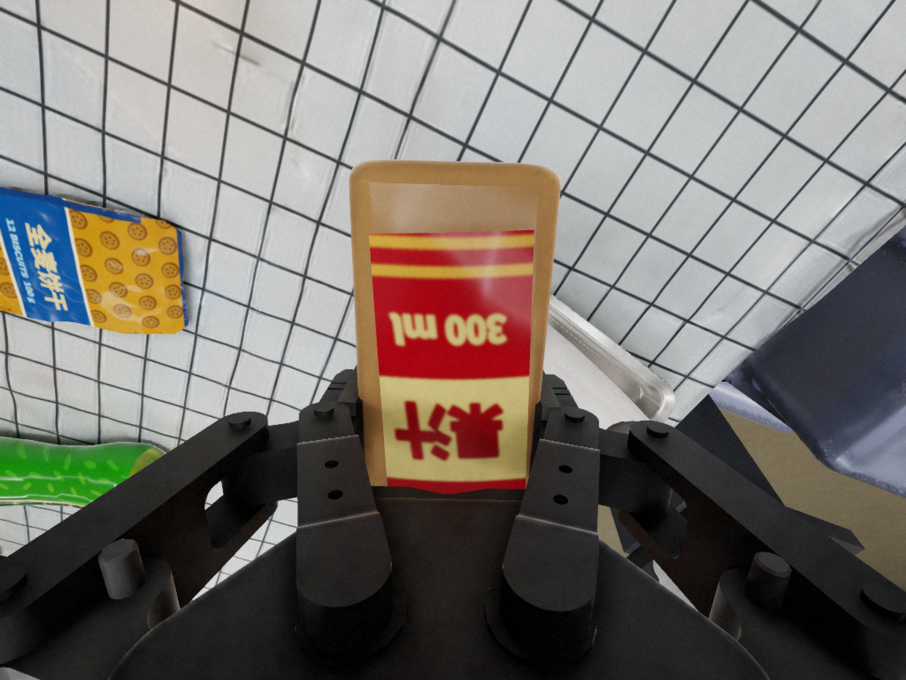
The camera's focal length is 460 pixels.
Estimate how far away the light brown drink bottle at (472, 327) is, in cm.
11.5
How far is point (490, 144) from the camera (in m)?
0.315
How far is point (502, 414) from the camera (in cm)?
12.1
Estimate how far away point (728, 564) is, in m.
0.083
